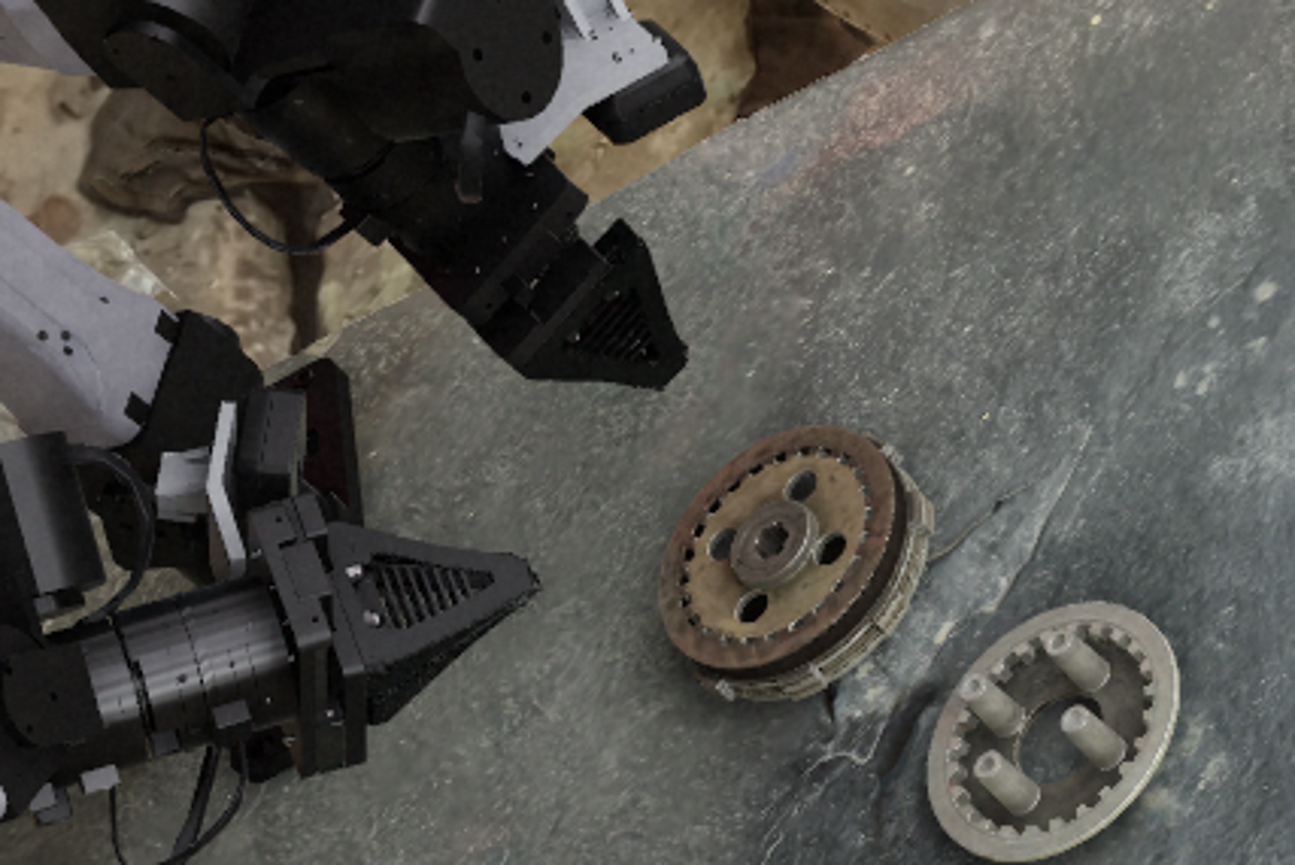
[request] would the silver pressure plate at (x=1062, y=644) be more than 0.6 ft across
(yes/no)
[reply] no
